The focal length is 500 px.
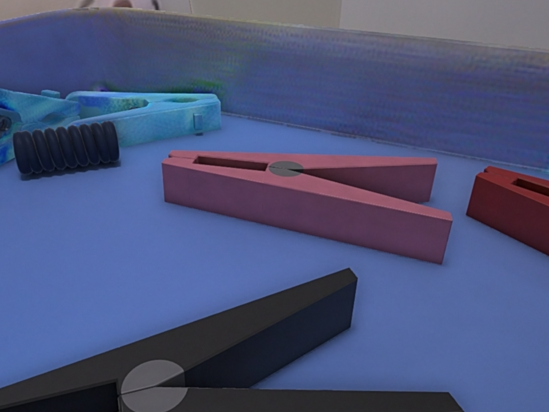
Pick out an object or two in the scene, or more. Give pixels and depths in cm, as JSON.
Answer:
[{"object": "pink peg", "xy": [207, 180], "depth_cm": 12.5}, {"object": "red peg", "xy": [497, 195], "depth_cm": 12.5}]

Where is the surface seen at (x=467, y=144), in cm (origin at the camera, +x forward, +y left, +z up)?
(16.4, -6.2, 2.0)

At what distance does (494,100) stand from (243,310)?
11.7 centimetres

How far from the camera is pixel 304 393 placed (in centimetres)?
6.9

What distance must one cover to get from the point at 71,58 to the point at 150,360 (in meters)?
0.159

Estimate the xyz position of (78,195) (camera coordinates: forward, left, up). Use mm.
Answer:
(135, 54, 3)

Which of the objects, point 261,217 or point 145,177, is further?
point 145,177

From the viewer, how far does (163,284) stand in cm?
10.4

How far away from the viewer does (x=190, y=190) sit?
5.05 inches

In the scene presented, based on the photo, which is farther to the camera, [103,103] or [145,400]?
[103,103]

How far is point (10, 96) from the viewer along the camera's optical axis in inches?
5.68

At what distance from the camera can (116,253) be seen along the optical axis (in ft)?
0.371

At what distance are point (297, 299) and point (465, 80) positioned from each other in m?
0.109

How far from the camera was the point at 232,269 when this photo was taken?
0.361ft

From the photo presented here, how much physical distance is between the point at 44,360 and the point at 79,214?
49mm

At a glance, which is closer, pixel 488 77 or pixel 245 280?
pixel 245 280

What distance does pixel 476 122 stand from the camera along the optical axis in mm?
161

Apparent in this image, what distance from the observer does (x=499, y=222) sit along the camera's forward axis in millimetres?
126
